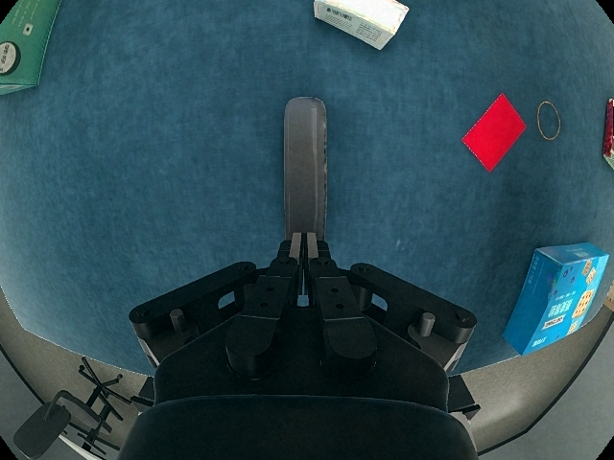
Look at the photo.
Input: Shift needed to aim at the red rectangle near <499, 116>, excluding any forward motion? Round it.
Output: 18 cm to the right; 10 cm up
Input: To get the tool pointing straight at the point at <584, 306>, which way do I go and by how much? Round it.
Output: 42 cm to the right; 11 cm down
Input: can u tell if the blue cookie box near <550, 315> is left or right of gripper
Output: Right
Input: How far does the hand have to reach forward to get level with the red rectangle near <499, 116>? Round it.
Output: 6 cm
